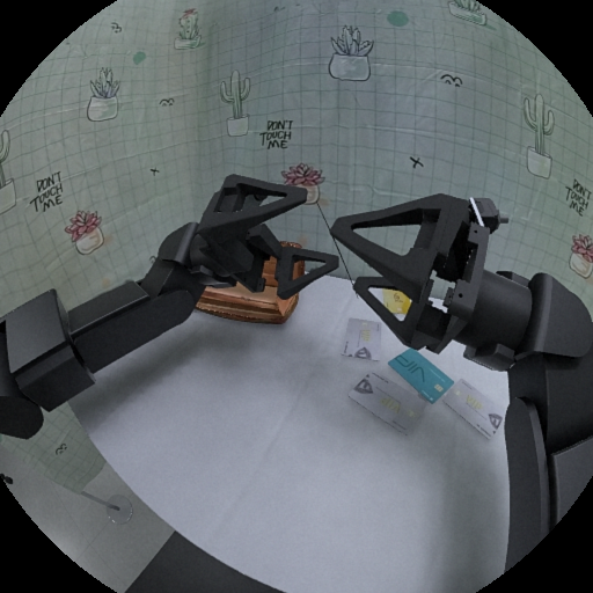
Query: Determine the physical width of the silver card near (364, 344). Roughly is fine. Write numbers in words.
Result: two inches
